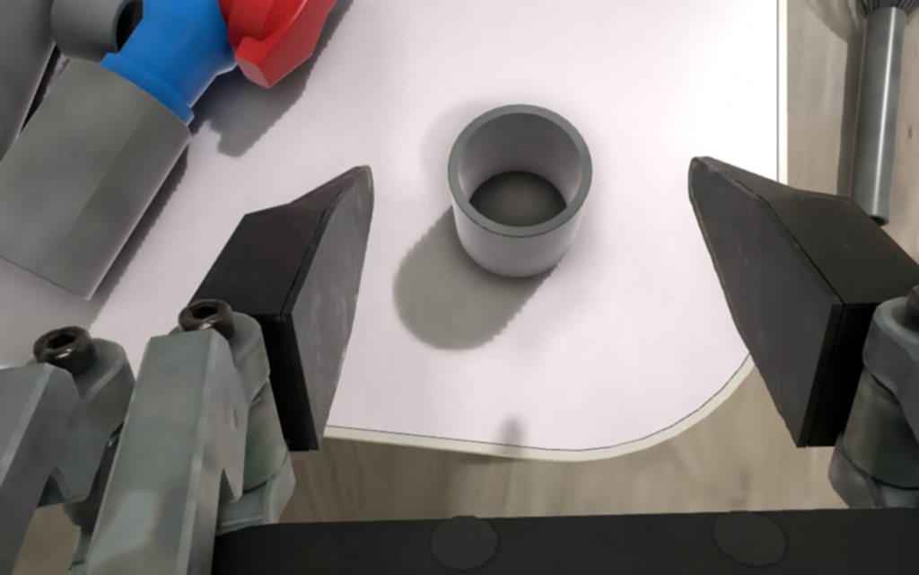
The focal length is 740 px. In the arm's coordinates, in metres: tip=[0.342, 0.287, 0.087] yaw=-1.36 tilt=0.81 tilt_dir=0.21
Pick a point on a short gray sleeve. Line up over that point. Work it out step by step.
Short gray sleeve: pixel (487, 135)
Going straight down, the gripper lands at: (520, 269)
Error right in the image ≈ -0.008 m
Error up in the image ≈ 0.026 m
Image right, in the arm's axes = (cos(yaw), sin(yaw)) = (cos(-1.36), sin(-1.36)) = (0.209, -0.978)
Image up, in the arm's axes = (-sin(yaw), cos(yaw)) = (0.978, 0.209)
Move = error right · image right + error up · image up = -0.008 · (0.209, -0.978) + 0.026 · (0.978, 0.209) = (0.024, 0.013) m
Target = tip + move = (0.342, 0.287) + (0.024, 0.013) = (0.366, 0.300) m
Distance to move = √(0.024² + 0.013²) = 0.027 m
Lined up before the move (within 0.02 m)? 0.027 ≥ 0.02, so no
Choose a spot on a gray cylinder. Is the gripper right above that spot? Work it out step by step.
Gray cylinder: pixel (872, 99)
Going straight down, the gripper lands at: (520, 269)
Error right in the image ≈ 0.218 m
Error up in the image ≈ 0.164 m
Image right, in the arm's axes = (cos(yaw), sin(yaw)) = (cos(-1.36), sin(-1.36)) = (0.209, -0.978)
Image up, in the arm's axes = (-sin(yaw), cos(yaw)) = (0.978, 0.209)
Move = error right · image right + error up · image up = 0.218 · (0.209, -0.978) + 0.164 · (0.978, 0.209) = (0.206, -0.179) m
Target = tip + move = (0.342, 0.287) + (0.206, -0.179) = (0.548, 0.108) m
Distance to move = √(0.206² + (-0.179)²) = 0.273 m
Lined up (within 0.02 m)? 0.273 ≥ 0.02, so no
